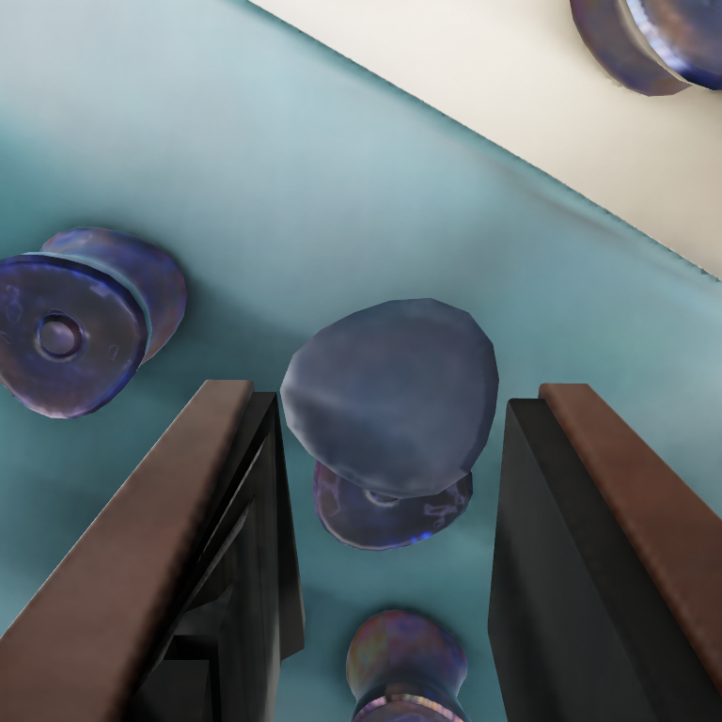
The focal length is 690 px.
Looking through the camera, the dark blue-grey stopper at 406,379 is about 6.1 centimeters away.
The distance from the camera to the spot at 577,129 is 9.7 centimeters.
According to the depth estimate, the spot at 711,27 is 7.4 centimeters from the camera.
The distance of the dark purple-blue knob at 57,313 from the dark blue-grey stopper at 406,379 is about 5.3 centimeters.
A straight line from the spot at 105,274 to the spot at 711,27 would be 7.6 centimeters long.
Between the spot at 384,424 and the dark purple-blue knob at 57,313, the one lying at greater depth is the dark purple-blue knob at 57,313.
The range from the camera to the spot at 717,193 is 10.0 centimeters.
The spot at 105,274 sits 8.8 centimeters from the camera.
